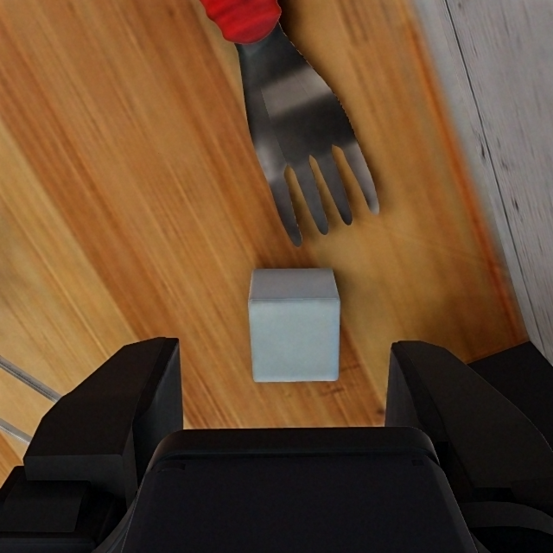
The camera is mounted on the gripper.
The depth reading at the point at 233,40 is 5 inches.
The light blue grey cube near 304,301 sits 6 inches from the camera.
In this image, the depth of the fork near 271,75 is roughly 5 inches.
